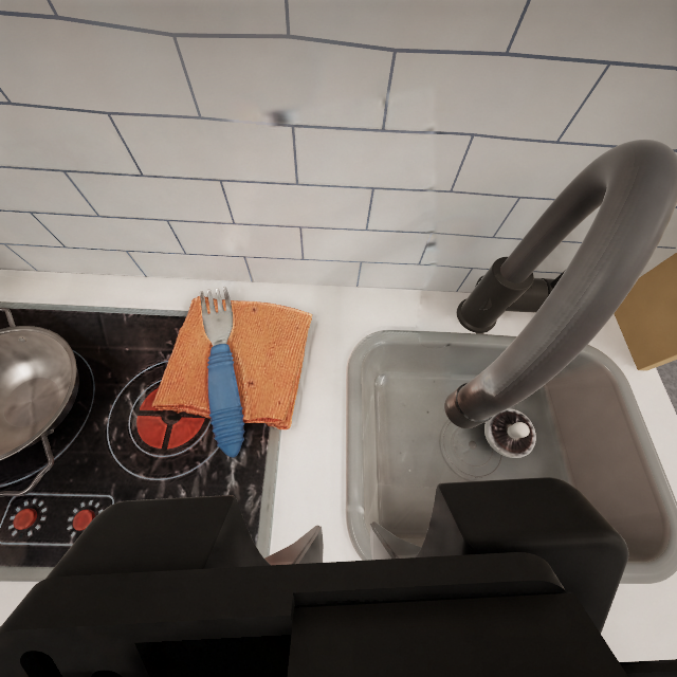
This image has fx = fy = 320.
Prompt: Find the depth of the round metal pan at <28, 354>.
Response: about 0.249 m

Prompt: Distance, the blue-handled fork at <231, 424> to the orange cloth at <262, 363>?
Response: about 0.053 m

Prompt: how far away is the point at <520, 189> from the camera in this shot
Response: about 0.211 m

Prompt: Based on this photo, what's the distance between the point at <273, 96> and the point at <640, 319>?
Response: about 0.344 m

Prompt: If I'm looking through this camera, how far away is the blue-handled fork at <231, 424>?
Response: about 0.228 m

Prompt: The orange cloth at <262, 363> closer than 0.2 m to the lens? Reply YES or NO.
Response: NO

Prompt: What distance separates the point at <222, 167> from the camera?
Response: about 0.201 m

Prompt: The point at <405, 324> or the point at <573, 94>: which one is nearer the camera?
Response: the point at <573, 94>

